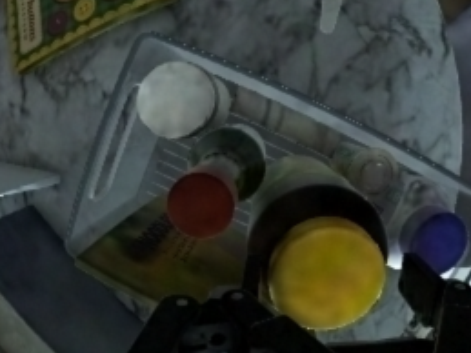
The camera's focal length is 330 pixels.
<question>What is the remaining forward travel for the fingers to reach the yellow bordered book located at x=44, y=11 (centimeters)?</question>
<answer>about 12.9 centimeters</answer>
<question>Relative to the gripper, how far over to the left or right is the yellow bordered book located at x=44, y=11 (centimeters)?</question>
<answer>25.8 centimeters to the left</answer>
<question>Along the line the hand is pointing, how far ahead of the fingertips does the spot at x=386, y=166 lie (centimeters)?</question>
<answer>about 5.6 centimeters</answer>
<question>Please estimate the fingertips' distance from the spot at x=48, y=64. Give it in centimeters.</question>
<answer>about 32.5 centimeters</answer>
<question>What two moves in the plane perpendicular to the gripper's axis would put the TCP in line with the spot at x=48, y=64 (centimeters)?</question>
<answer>25.9 centimeters to the left / 13.6 centimeters up</answer>
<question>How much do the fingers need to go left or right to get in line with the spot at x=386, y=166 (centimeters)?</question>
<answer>4.6 centimeters to the right</answer>
